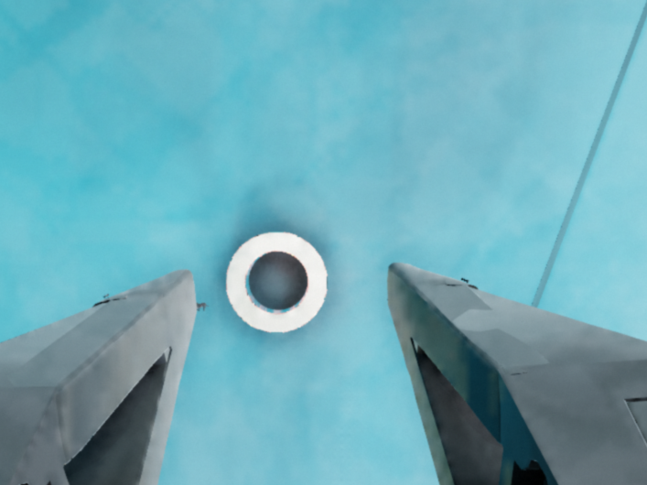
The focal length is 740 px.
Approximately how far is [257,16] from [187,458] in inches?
4.58

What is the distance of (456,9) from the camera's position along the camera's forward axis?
0.193m

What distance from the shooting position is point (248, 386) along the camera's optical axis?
0.191m

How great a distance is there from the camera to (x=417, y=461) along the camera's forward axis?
192 millimetres

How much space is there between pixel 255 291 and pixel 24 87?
0.079 meters

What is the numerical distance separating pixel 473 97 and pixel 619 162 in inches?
1.65

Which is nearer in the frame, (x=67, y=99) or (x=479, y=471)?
(x=479, y=471)

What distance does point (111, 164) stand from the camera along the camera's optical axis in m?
0.191

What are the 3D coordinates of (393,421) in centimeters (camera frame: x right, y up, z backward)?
(1.8, -4.7, -19.2)

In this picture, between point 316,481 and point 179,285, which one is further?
point 316,481

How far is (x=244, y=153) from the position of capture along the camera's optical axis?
0.628 feet

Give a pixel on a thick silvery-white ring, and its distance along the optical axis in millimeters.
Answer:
(247, 251), 181 millimeters

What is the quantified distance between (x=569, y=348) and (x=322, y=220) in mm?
101

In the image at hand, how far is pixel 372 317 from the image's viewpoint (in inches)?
7.55

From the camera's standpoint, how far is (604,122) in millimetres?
193

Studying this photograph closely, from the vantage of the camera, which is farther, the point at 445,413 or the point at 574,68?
the point at 574,68

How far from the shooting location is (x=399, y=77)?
19.2 centimetres

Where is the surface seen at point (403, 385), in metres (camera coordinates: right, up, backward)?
(0.021, -0.038, -0.192)
